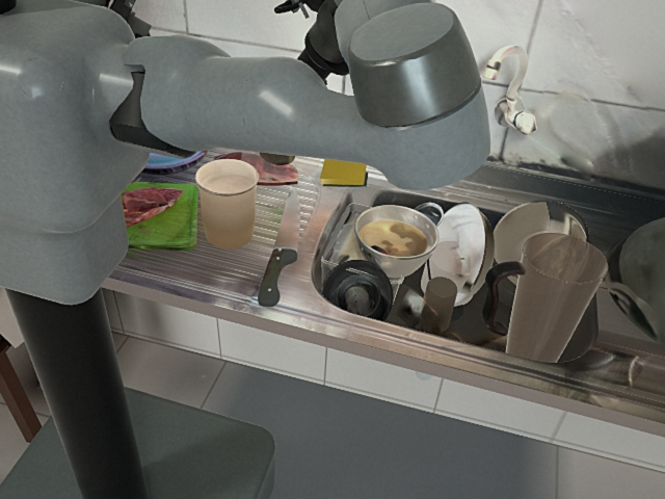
### what is distance of the cream-white container located at (236,180) to the camera
Report lengths in centimetres.
The cream-white container located at (236,180) appears at a camera distance of 114 cm.

### depth of the white tap located at (511,109)
Report lengths in centimetres.
The depth of the white tap located at (511,109) is 121 cm.

### The metal bowl located at (409,240) — depth, in centimetres?
From the viewpoint of this photo, the metal bowl located at (409,240) is 122 cm away.

### Along the viewing direction, how far away is pixel (512,267), in centimetres?
Measured from the camera, pixel (512,267) is 104 cm away.

### If I drew a straight line from the metal bowl located at (409,240) to the knife located at (290,218), how long would it be, in centimetres?
The metal bowl located at (409,240) and the knife located at (290,218) are 24 cm apart.

### Is pixel (177,455) nearer the camera than pixel (417,308) is?
no

